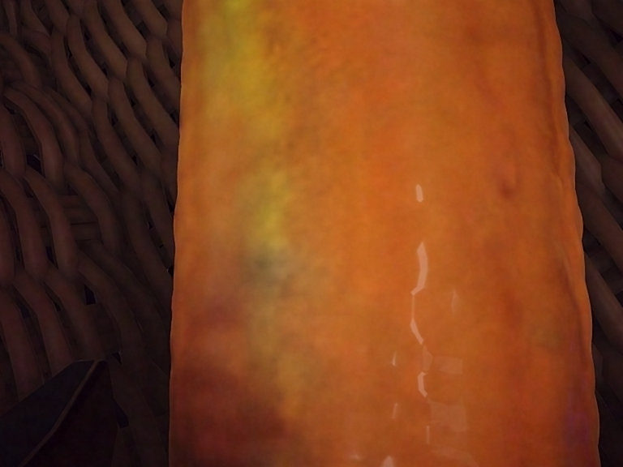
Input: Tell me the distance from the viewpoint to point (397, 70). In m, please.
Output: ~0.065 meters
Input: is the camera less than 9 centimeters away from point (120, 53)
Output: No
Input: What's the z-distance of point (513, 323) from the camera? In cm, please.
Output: ~6.2 centimeters
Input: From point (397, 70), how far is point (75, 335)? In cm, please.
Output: ~6.8 centimeters
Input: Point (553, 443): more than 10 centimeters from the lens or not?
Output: No
